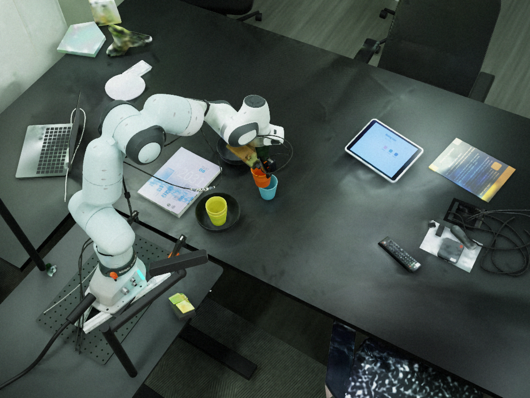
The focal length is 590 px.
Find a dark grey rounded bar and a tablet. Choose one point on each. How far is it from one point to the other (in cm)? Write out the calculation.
Dark grey rounded bar: pixel (458, 233), depth: about 217.3 cm
Tablet: pixel (375, 137), depth: about 240.1 cm
Difference in the image plane: about 46.0 cm
Depth difference = 240.1 - 217.3 = 22.8 cm
Distance = sqrt(difference in the image plane^2 + depth difference^2) = sqrt(46.0^2 + 22.8^2) = 51.3 cm
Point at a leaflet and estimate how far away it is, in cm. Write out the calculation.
Pixel: (482, 179)
Opposite edges: (443, 151), (501, 186)
Apparent size = sqrt((501 - 443)^2 + (186 - 151)^2) = 68 px
True size: about 26.7 cm
Distance from the camera = focal length * true size / apparent size = 590 * 26.7 / 68 = 231.7 cm
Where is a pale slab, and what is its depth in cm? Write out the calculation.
Pixel: (74, 43)
Opposite edges: (65, 35), (105, 41)
Apparent size = sqrt((105 - 65)^2 + (41 - 35)^2) = 40 px
True size: about 20.6 cm
Distance from the camera = focal length * true size / apparent size = 590 * 20.6 / 40 = 303.9 cm
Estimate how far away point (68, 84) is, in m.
2.725
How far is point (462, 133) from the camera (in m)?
2.475
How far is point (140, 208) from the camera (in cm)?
230.6
